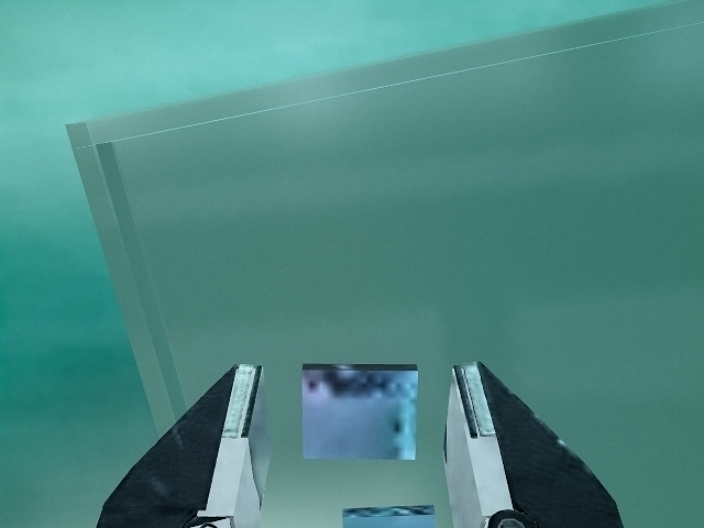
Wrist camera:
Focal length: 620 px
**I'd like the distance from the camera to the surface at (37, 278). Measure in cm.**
17.7 centimeters

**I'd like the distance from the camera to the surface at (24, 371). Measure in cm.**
18.4 centimeters

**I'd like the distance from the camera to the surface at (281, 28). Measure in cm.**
16.0 centimeters

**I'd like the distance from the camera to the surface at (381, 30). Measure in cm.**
16.0 centimeters

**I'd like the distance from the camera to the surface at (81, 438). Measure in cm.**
18.9 centimeters

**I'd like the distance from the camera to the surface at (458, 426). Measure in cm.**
12.6 centimeters

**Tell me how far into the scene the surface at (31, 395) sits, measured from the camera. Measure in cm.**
18.6 centimeters

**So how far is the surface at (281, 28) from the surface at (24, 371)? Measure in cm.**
12.3 centimeters

